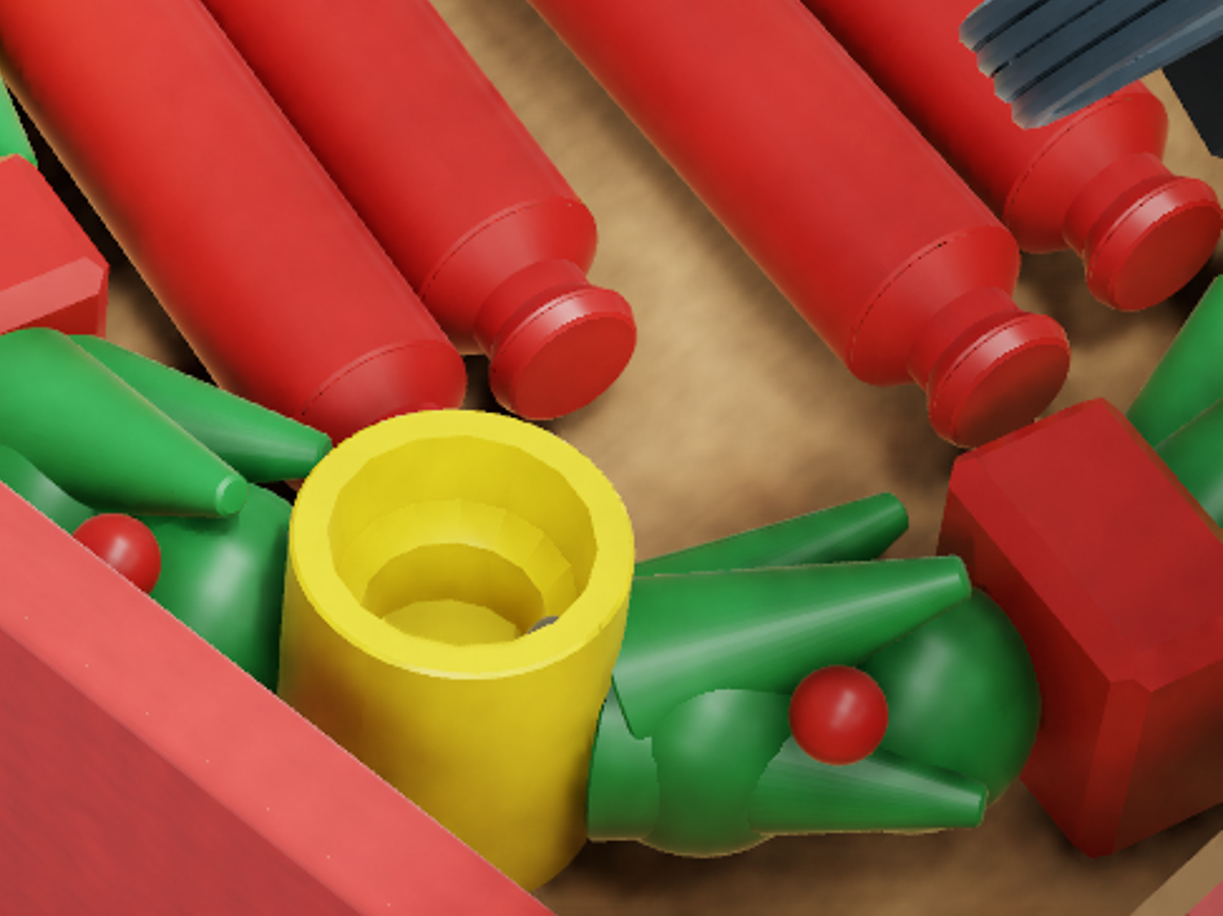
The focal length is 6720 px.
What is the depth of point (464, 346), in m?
0.508
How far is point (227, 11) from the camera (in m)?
0.521
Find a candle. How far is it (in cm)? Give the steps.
Position in the image: (290, 283)
Edge pixels: (126, 253), (294, 130)
Size in the image = sqrt((294 - 126)**2 + (253 - 130)**2) = 208 px
Physical size ~ 1.6 cm
Distance from the camera = focal length * physical size / size in the image = 6720 * 1.6 / 208 = 51.7 cm
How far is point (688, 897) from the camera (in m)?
0.480
